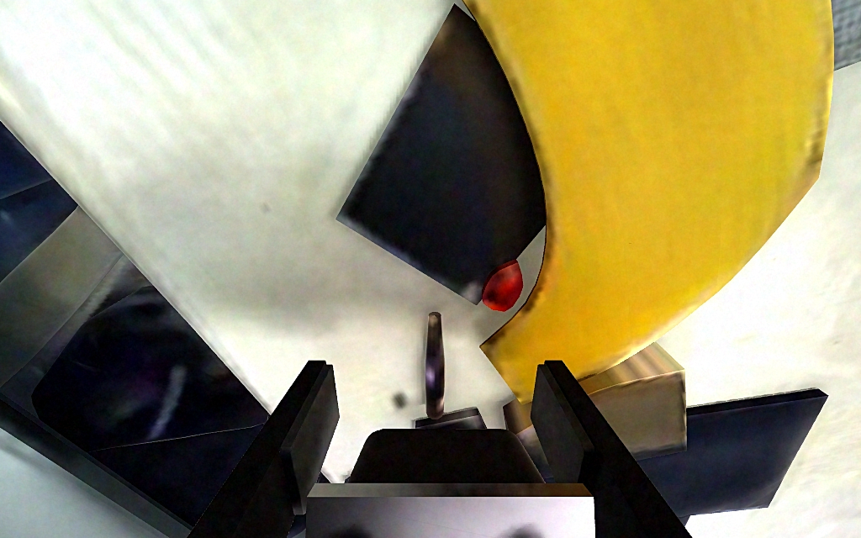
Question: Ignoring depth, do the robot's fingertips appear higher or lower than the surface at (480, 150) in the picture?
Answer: lower

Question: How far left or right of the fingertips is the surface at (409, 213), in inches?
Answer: 0.4 inches to the left

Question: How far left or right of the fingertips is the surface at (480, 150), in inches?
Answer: 0.7 inches to the right

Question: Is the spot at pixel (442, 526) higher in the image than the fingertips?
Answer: no

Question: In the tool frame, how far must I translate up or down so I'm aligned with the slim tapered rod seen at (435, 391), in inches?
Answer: 1.3 inches down

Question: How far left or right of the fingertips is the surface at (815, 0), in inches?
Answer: 4.4 inches to the right

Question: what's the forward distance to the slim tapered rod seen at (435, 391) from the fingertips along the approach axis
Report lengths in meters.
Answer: 0.035 meters

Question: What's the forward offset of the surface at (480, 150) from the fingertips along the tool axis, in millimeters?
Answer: 29 millimeters

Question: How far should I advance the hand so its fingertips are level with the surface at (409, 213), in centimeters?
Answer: 3.1 centimeters

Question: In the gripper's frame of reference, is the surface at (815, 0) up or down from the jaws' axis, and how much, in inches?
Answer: 5.1 inches up

